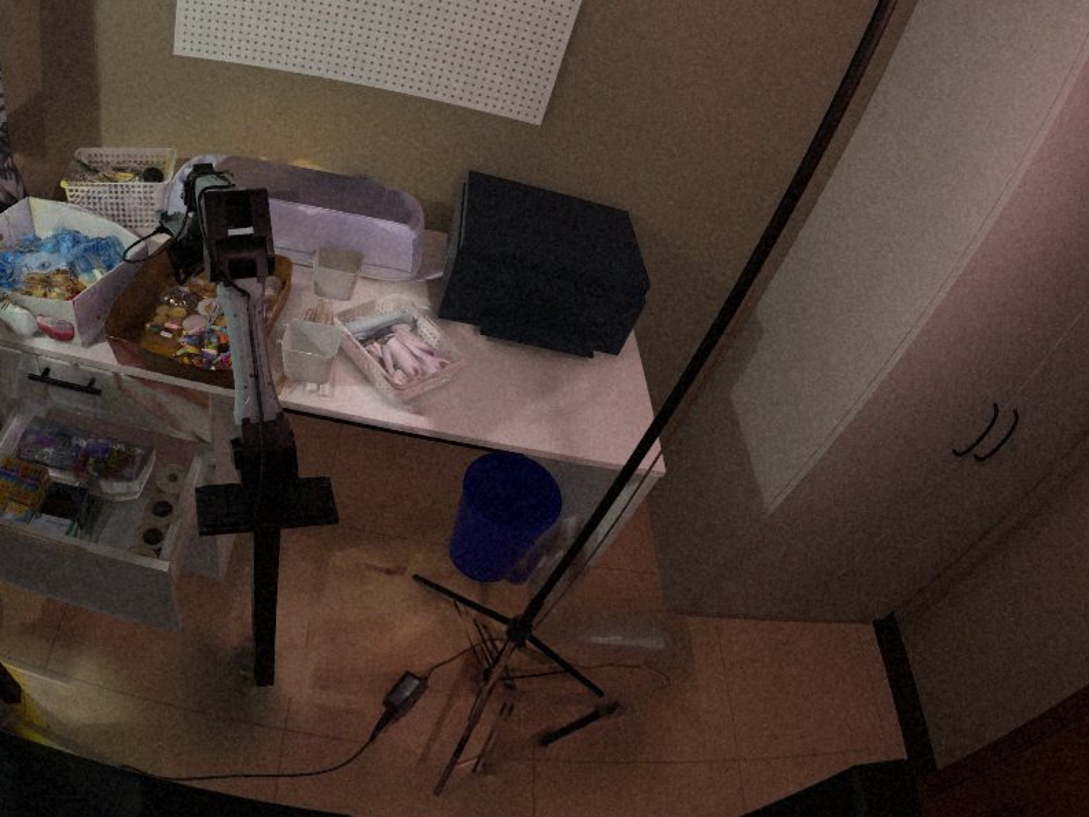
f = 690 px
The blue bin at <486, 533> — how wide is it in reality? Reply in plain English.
My estimate is 0.24 m.
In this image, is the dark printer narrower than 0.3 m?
no
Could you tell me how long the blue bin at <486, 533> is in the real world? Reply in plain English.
Roughly 0.36 m at its longest.
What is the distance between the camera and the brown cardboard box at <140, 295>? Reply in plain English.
Around 1.19 m.
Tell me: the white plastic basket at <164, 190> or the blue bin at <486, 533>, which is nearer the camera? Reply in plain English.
The white plastic basket is closest.
